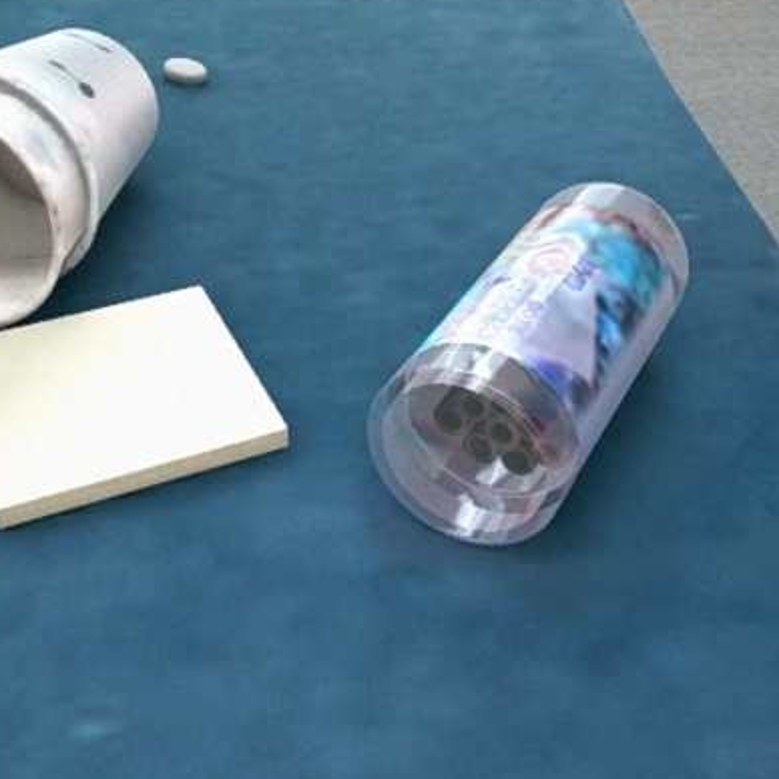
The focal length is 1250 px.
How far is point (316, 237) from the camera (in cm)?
43.6
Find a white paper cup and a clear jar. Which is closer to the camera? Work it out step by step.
White paper cup: at (97, 67), depth: about 41.3 cm
Clear jar: at (591, 282), depth: about 32.8 cm
Comparison: 32.8 < 41.3
Closer to the camera: clear jar
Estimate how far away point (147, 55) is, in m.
0.554
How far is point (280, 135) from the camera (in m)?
0.496
